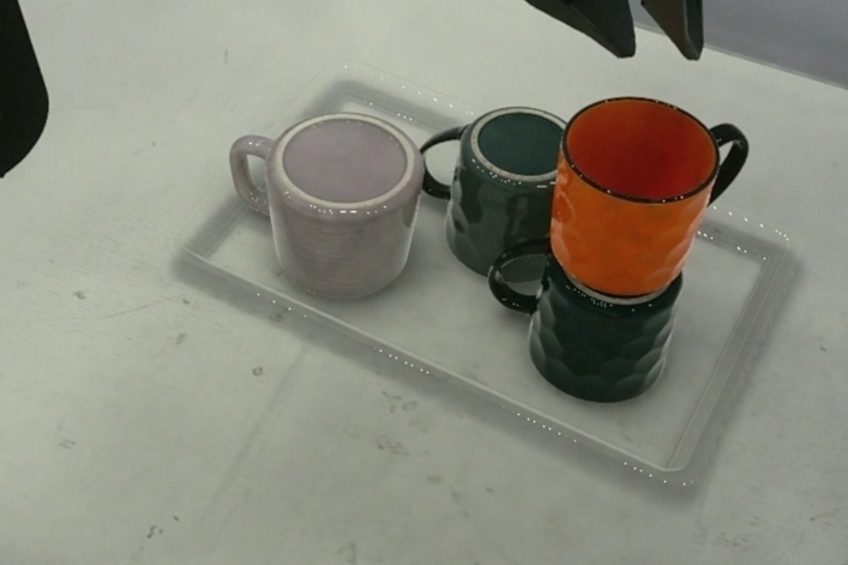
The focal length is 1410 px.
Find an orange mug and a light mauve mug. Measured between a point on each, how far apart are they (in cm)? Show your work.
Orange mug: pixel (626, 180), depth ≈ 88.0 cm
Light mauve mug: pixel (349, 209), depth ≈ 88.9 cm
Difference across the image ≈ 17.4 cm
Depth difference = 88.9 - 88.0 = 0.9 cm
Straight-line distance = √(difference across the image² + depth difference²) = √(17.4² + 0.9²) = 17.4 cm
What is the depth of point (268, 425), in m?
0.878
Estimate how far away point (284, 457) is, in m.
0.861
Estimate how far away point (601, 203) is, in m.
0.787
